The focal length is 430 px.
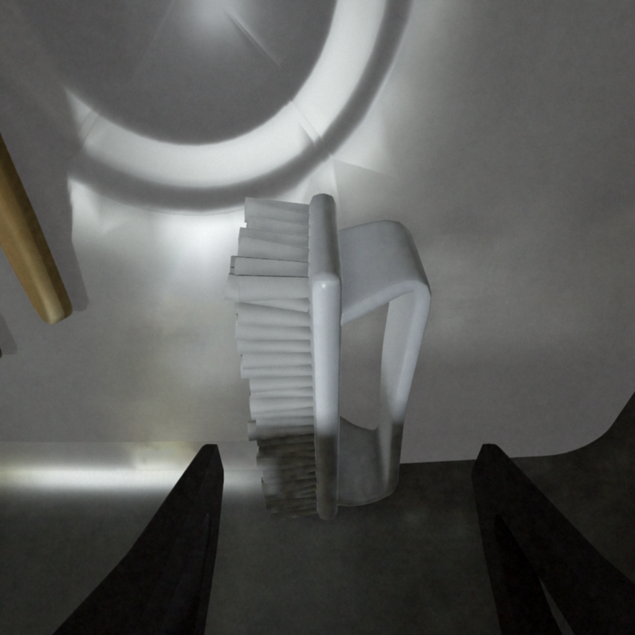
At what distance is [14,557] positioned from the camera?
0.154m

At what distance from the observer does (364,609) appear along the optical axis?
0.140m

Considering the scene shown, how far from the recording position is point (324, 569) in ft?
0.487

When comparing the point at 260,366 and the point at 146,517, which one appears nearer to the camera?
the point at 260,366

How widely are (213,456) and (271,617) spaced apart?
0.253 feet

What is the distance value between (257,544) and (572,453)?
12.1cm

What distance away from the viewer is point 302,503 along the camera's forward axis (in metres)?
0.122

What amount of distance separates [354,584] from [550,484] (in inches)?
3.23

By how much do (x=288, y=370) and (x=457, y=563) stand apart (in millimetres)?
110

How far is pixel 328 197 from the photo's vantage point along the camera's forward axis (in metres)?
0.094

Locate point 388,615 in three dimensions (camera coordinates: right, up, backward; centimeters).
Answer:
(2.3, -9.6, -13.9)

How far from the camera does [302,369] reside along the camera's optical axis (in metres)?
0.086

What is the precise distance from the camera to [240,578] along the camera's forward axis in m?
0.148

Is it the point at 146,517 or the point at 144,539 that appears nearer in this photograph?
the point at 144,539

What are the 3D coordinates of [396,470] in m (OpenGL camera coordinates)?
(0.022, -0.043, -0.120)

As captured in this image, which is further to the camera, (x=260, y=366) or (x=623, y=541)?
(x=623, y=541)

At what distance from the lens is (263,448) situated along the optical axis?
104 mm
